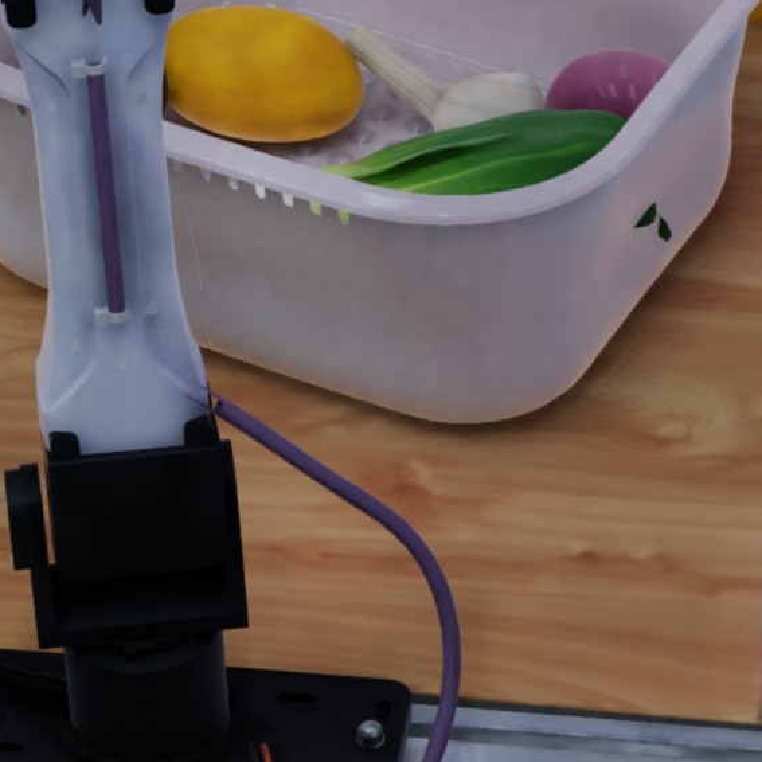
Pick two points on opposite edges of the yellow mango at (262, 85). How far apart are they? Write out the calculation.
Real span: about 5.9 cm
Endpoints: (259, 141), (268, 8)
Apparent span = sqrt((268 - 259)^2 + (141 - 8)^2) = 133 px
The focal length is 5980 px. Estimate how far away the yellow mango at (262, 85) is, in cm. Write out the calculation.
Distance from the camera = focal length * real span / apparent span = 5980 * 5.9 / 133 = 265.3 cm
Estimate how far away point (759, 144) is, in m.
2.642
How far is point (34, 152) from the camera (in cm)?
250.5
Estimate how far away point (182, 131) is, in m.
2.434
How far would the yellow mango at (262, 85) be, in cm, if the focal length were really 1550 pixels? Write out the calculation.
Distance from the camera = focal length * real span / apparent span = 1550 * 5.9 / 133 = 68.8 cm
